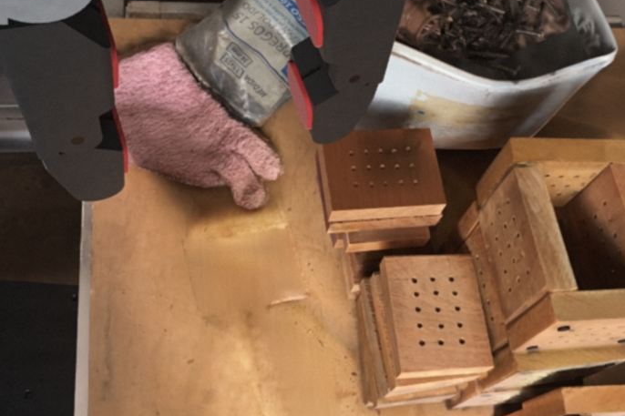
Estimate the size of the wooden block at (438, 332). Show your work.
Real size: about 8.8 cm
Endpoints: (428, 255), (445, 375)
Size in pixels = sqrt((445 - 428)^2 + (375 - 255)^2) = 121 px
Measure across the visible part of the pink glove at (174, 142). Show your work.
Real size: about 9.3 cm
Endpoints: (147, 169), (219, 100)
Size in pixels = sqrt((219 - 147)^2 + (169 - 100)^2) = 100 px
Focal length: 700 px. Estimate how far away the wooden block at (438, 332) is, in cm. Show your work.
Distance from the camera = focal length * real size / size in pixels = 700 * 8.8 / 121 = 50.9 cm
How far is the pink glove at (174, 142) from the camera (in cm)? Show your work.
Distance from the camera = focal length * real size / size in pixels = 700 * 9.3 / 100 = 65.1 cm
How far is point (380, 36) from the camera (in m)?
0.317
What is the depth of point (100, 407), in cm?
54.4
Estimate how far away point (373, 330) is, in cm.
53.3
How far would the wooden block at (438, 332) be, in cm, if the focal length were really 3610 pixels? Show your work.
Distance from the camera = focal length * real size / size in pixels = 3610 * 8.8 / 121 = 262.5 cm
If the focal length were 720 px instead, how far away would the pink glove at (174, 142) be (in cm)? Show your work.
Distance from the camera = focal length * real size / size in pixels = 720 * 9.3 / 100 = 67.0 cm
